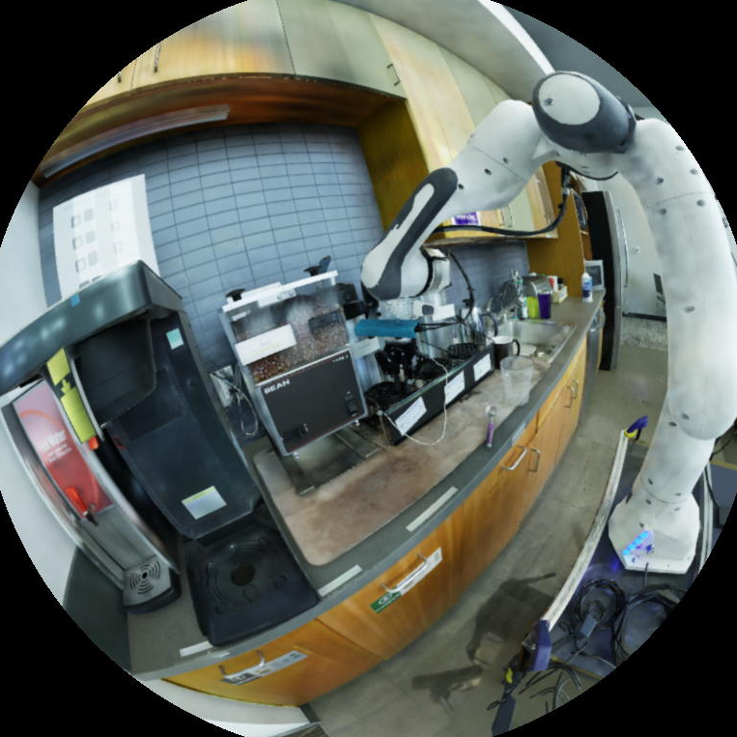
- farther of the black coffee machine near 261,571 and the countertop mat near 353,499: The countertop mat.
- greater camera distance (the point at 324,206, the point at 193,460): The point at 324,206.
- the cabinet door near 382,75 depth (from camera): 19.5 inches.
